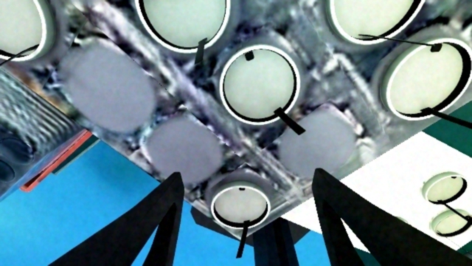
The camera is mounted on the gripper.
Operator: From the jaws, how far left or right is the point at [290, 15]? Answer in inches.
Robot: 0.9 in to the right
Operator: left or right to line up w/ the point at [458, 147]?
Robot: right
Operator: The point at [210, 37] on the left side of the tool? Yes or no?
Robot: yes
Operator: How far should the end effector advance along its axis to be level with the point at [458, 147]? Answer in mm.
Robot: 113 mm
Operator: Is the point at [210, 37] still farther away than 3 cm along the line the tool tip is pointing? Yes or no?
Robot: yes
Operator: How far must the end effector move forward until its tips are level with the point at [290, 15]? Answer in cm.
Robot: 5.2 cm
